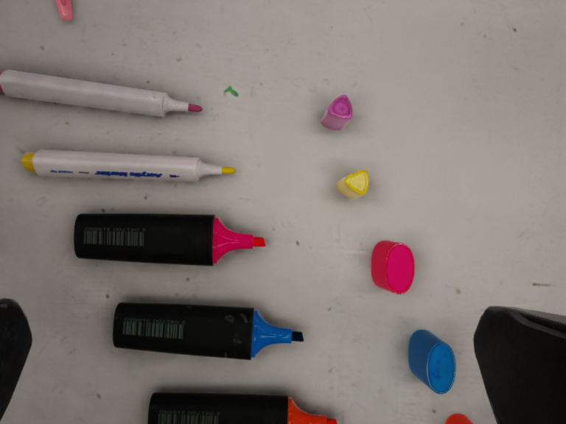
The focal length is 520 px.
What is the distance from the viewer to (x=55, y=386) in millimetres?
284

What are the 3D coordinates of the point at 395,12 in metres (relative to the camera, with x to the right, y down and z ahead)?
(0.065, -0.115, 0.299)

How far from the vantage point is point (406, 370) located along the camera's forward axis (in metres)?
0.293

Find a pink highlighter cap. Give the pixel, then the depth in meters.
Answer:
[391, 273], 0.263 meters

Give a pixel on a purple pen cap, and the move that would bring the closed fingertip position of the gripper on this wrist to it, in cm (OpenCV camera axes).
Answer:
(340, 118), offset (3.5, -6.3, 17.3)

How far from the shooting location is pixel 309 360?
291 millimetres

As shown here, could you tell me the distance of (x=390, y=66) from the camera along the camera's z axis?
0.977 feet

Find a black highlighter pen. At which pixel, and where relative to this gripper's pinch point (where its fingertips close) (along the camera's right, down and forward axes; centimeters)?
[231,330], offset (-2.1, 4.7, 18.0)

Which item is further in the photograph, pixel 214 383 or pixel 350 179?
pixel 214 383

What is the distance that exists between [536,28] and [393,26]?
0.084 meters

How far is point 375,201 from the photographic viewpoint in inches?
11.62

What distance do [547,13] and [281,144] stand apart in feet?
0.568

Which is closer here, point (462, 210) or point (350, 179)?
point (350, 179)

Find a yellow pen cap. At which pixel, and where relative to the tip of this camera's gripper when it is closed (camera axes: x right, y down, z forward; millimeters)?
[354, 180], offset (43, -31, 172)

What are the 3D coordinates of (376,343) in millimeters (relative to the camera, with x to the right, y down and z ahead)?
(53, 74, 293)

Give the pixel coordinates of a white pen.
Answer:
(57,90)

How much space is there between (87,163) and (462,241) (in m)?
0.211

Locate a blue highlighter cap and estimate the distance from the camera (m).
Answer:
(422, 358), 0.268 m

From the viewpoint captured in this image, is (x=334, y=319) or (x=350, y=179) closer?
(x=350, y=179)

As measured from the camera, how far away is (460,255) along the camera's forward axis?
0.296 m

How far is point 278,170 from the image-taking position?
0.293 m

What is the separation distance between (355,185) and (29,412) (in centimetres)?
21.5

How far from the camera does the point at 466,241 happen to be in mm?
297
